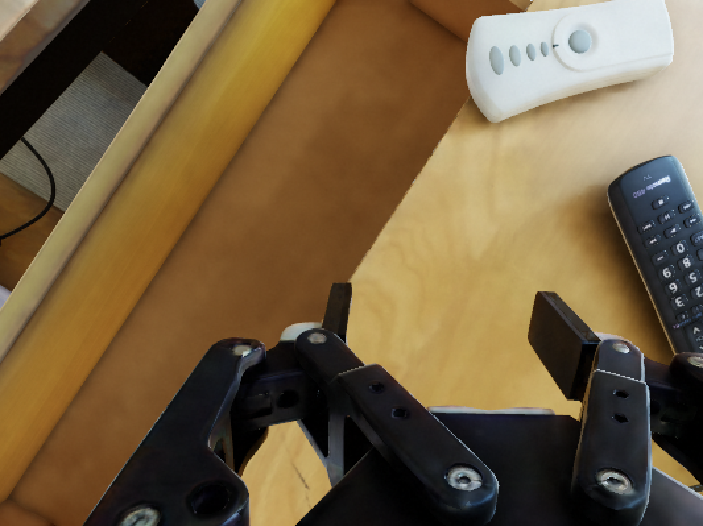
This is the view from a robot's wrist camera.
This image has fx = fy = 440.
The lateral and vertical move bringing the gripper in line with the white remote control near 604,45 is 117 mm to the right and 104 mm up.
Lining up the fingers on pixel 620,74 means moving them 133 mm to the right and 88 mm up.
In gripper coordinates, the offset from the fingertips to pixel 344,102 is 54 mm to the left, 68 mm up and 385 mm forward.
